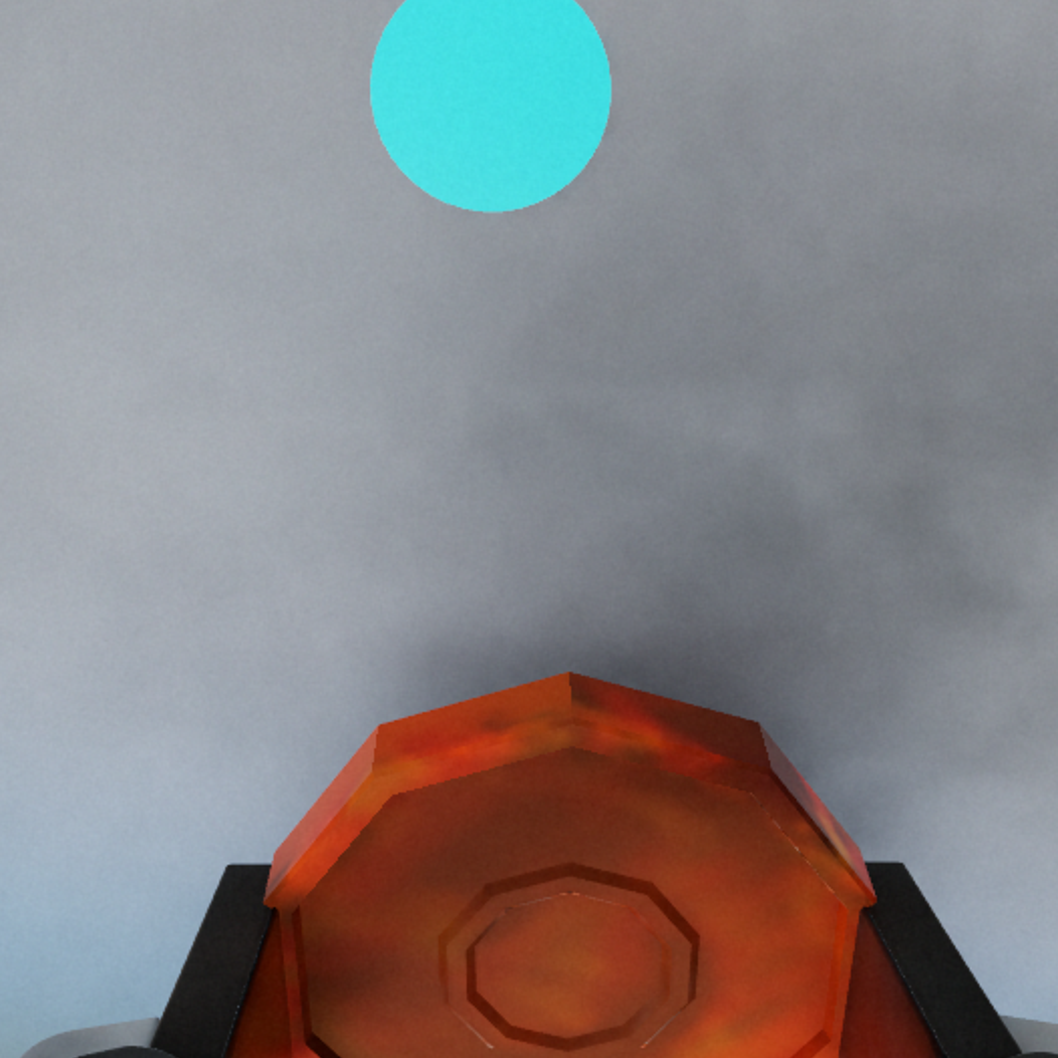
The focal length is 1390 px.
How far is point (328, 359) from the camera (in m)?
0.149
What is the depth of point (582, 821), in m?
0.135
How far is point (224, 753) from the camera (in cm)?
17.4
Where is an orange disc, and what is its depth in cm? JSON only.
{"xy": [698, 896], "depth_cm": 13.9}
